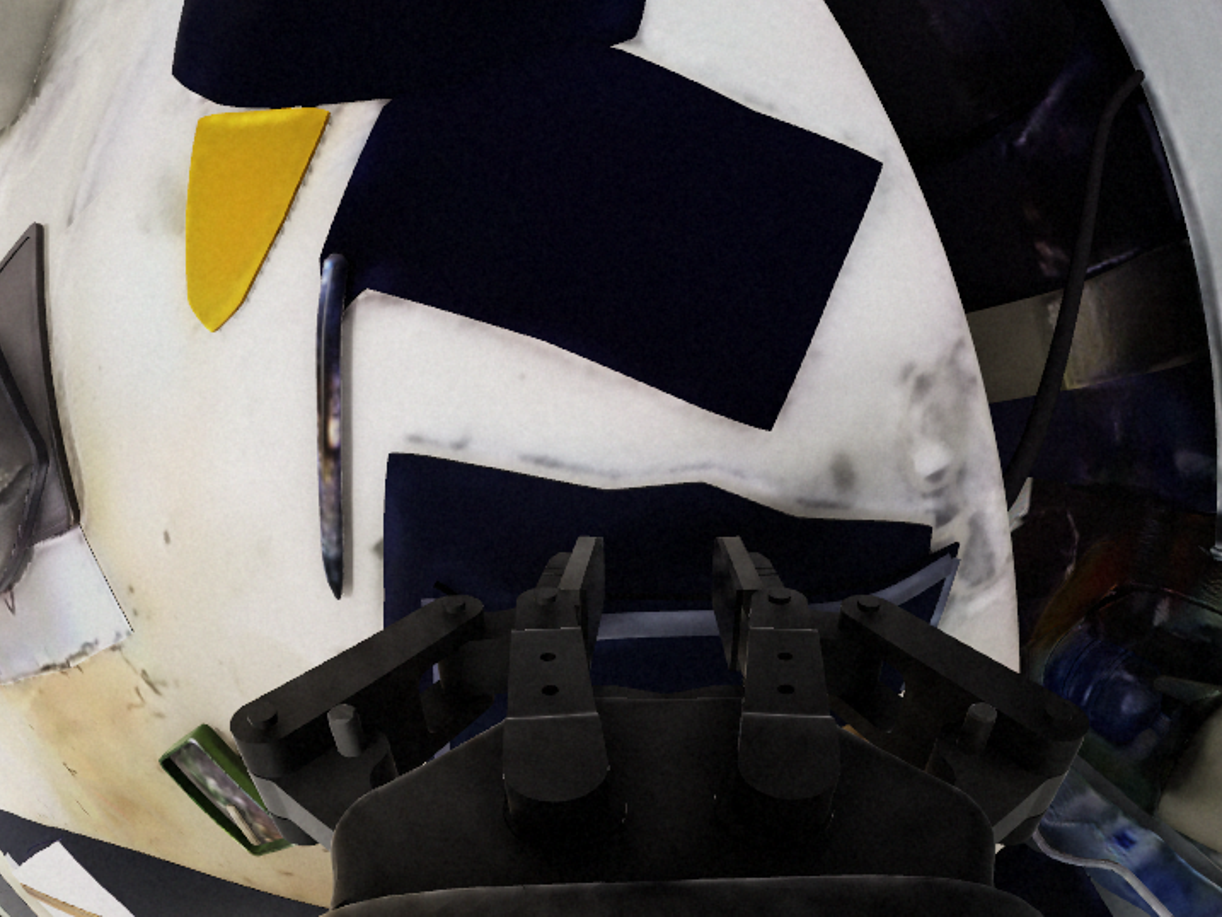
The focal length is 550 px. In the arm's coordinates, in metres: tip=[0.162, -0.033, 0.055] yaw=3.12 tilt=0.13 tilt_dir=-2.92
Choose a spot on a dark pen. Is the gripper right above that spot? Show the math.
Dark pen: pixel (331, 321)
Spot straight below the gripper: (637, 519)
Gap right in the picture ~ -0.114 m
Gap up in the picture ~ 0.077 m
Picture right, in the arm's axes = (cos(yaw), sin(yaw)) = (cos(3.12), sin(3.12)) = (-1.000, 0.022)
Picture up, in the arm's axes = (-sin(yaw), cos(yaw)) = (-0.022, -1.000)
Move = gap right * picture right + gap up * picture up = -0.114 * (-1.000, 0.022) + 0.077 * (-0.022, -1.000) = (0.112, -0.080) m
Goal = tip + move = (0.162, -0.033) + (0.112, -0.080) = (0.274, -0.113) m
Length of the move = sqrt(0.112**2 + (-0.080)**2) = 0.138 m
Lined up (within 0.02 m)? 0.138 >= 0.02, so no
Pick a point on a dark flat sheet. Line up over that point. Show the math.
Dark flat sheet: pixel (481, 190)
Spot straight below the gripper: (637, 519)
Gap right in the picture ~ -0.057 m
Gap up in the picture ~ 0.124 m
Picture right, in the arm's axes = (cos(yaw), sin(yaw)) = (cos(3.12), sin(3.12)) = (-1.000, 0.022)
Picture up, in the arm's axes = (-sin(yaw), cos(yaw)) = (-0.022, -1.000)
Move = gap right * picture right + gap up * picture up = -0.057 * (-1.000, 0.022) + 0.124 * (-0.022, -1.000) = (0.054, -0.125) m
Goal = tip + move = (0.162, -0.033) + (0.054, -0.125) = (0.216, -0.158) m
Length of the move = sqrt(0.054**2 + (-0.125)**2) = 0.136 m
Lined up before moving (within 0.02 m)? 0.136 >= 0.02, so no
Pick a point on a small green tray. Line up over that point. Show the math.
Small green tray: pixel (208, 735)
Spot straight below the gripper: (637, 519)
Gap right in the picture ~ -0.229 m
Gap up in the picture ~ -0.130 m
Picture right, in the arm's axes = (cos(yaw), sin(yaw)) = (cos(3.12), sin(3.12)) = (-1.000, 0.022)
Picture up, in the arm's axes = (-sin(yaw), cos(yaw)) = (-0.022, -1.000)
Move = gap right * picture right + gap up * picture up = -0.229 * (-1.000, 0.022) + (-0.130) * (-0.022, -1.000) = (0.232, 0.125) m
Goal = tip + move = (0.162, -0.033) + (0.232, 0.125) = (0.394, 0.092) m
Length of the move = sqrt(0.232**2 + 0.125**2) = 0.264 m
Lined up before moving (within 0.02 m)? 0.264 >= 0.02, so no
